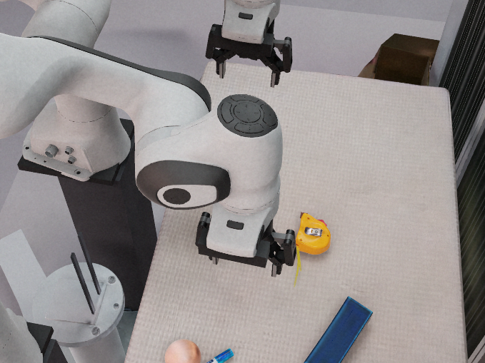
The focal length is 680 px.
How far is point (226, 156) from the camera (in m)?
0.777
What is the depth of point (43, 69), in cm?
69.8
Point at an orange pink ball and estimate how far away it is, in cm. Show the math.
Position in the image: (189, 359)
Edge pixels: (165, 357), (201, 357)
Apparent span = 201 − 165 = 36 px
Physical span ≈ 6.1 cm
Depth = focal length × physical span / apparent span = 680 × 6.1 / 36 = 115.2 cm
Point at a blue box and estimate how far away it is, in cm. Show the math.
Position in the image: (347, 322)
Edge pixels: (323, 333), (350, 350)
Apparent span = √((350 − 323)² + (350 − 333)²) = 32 px
Physical span ≈ 5.5 cm
Depth = focal length × physical span / apparent span = 680 × 5.5 / 32 = 116.9 cm
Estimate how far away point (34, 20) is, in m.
1.129
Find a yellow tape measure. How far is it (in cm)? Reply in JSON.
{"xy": [317, 244], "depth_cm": 130.9}
